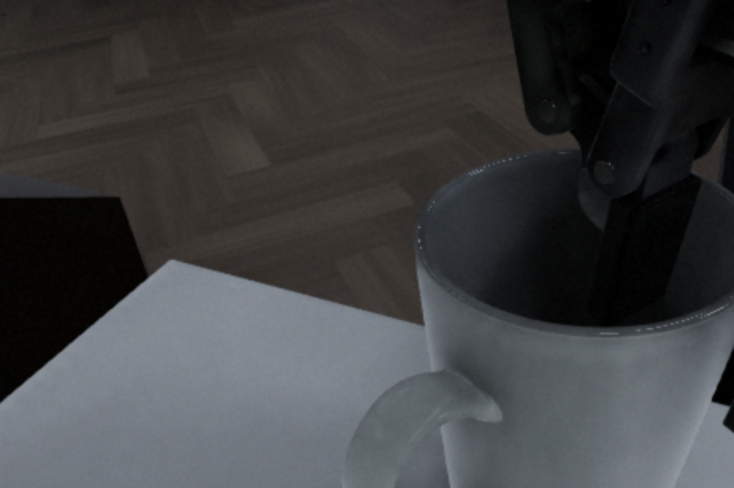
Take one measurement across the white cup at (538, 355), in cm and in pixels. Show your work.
Actual size ≈ 7.4 cm
Edges: (423, 312), (703, 416)
Size in the image = sqrt((703 - 423)^2 + (416 - 312)^2) = 299 px
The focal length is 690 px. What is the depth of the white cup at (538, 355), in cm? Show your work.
Distance = focal length * actual size / size in the image = 690 * 7.4 / 299 = 17.1 cm
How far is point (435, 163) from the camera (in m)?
2.000
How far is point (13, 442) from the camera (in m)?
0.316
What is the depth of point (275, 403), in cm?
31.7
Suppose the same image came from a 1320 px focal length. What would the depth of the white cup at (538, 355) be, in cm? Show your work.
Distance = focal length * actual size / size in the image = 1320 * 7.4 / 299 = 32.7 cm
